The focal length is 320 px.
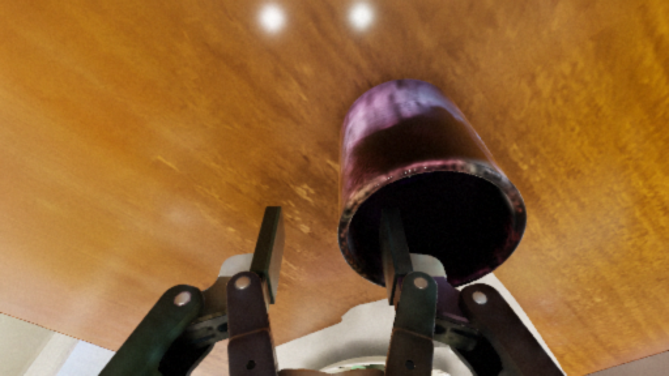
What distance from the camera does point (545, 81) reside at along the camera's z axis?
0.645ft

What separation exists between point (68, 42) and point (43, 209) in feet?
0.51

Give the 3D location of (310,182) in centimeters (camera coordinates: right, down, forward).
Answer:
(-1.8, -0.4, 24.6)

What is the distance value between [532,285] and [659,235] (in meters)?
0.11

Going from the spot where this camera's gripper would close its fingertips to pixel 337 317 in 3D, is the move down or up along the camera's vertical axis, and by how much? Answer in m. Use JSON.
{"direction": "down", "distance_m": 0.131}

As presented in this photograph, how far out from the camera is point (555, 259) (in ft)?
0.97

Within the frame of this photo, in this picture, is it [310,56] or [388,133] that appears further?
[310,56]

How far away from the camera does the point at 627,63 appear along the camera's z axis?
0.19 meters

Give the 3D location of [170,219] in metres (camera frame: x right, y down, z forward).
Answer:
(-0.138, 0.027, 0.272)

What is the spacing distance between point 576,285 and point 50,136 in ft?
1.53

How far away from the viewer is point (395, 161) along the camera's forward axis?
0.13 meters

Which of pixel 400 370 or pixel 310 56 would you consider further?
pixel 310 56

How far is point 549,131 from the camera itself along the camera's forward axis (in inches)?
8.54

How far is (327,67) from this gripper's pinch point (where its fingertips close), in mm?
95

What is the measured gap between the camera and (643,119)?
0.692 feet

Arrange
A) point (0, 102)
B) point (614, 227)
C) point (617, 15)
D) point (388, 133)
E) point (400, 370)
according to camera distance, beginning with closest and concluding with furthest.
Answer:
point (400, 370)
point (388, 133)
point (617, 15)
point (0, 102)
point (614, 227)

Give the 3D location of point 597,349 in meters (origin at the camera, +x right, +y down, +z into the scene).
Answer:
(0.323, 0.198, 0.395)

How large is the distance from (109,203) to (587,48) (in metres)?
0.35

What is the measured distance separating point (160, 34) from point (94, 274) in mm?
260

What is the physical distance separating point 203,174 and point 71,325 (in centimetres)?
30.5

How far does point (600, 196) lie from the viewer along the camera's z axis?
25.0cm

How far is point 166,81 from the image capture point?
0.20m

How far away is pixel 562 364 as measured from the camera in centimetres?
42.2

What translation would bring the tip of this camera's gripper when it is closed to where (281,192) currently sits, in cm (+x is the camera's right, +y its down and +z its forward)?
(-4.1, -1.1, 9.7)

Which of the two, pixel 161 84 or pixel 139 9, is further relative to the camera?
pixel 161 84

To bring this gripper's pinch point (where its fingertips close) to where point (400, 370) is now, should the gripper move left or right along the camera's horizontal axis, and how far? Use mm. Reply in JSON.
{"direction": "right", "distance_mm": 18}

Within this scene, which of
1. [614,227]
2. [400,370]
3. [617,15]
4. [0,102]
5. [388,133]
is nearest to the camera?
[400,370]
